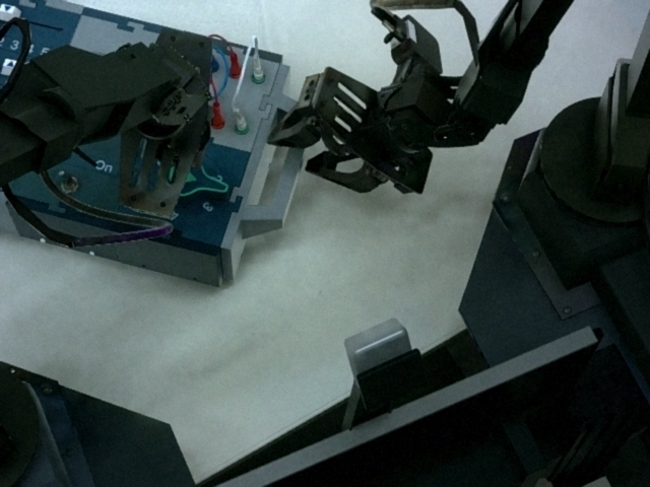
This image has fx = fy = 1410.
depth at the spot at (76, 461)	1.16 m
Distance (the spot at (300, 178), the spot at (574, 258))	0.32 m
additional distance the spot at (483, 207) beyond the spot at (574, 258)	0.19 m
